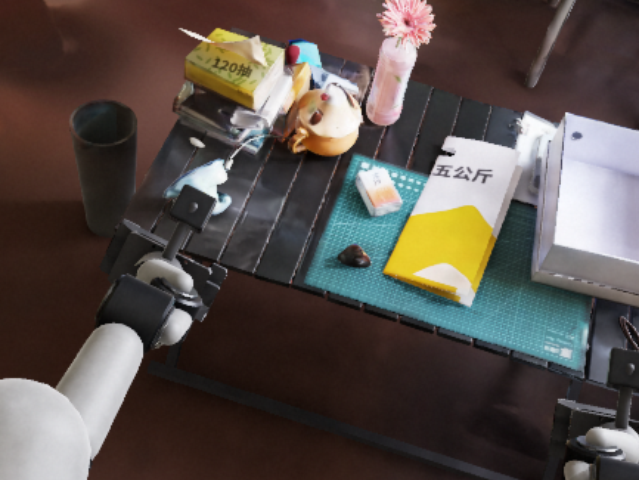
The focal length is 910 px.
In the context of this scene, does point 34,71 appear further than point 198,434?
Yes

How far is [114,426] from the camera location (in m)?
1.731

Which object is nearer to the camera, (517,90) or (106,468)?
(106,468)

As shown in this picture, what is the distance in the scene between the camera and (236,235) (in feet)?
4.761

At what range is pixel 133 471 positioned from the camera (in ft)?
5.519

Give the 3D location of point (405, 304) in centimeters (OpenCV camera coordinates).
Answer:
(13.2, 10.0, 140.7)

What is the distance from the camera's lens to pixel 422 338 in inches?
76.00

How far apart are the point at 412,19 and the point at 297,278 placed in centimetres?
46.2

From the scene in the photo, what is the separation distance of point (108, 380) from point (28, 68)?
5.374 feet

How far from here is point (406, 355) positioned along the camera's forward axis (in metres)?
1.901

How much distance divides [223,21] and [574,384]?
1.373 m

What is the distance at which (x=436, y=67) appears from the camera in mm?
2467

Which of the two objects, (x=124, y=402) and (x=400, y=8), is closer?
(x=400, y=8)

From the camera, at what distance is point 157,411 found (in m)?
1.759

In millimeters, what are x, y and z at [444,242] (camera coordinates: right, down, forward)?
(203, 4, 1470)

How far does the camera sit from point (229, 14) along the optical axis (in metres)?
2.494

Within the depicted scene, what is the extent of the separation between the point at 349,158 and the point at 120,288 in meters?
0.775
